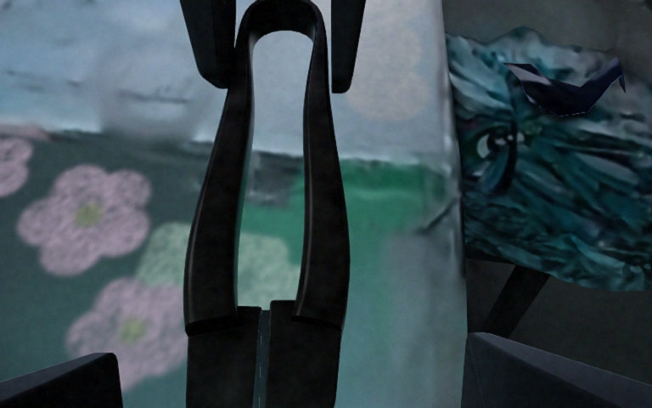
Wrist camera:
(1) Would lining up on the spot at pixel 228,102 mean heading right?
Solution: no
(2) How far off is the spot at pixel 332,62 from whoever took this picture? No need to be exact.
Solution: about 10 cm
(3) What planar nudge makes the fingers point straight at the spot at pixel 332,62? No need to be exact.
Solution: right by 1 cm, then up by 4 cm
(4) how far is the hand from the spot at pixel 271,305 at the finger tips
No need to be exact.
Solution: about 1 cm
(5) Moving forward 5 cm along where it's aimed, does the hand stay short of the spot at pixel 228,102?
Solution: no
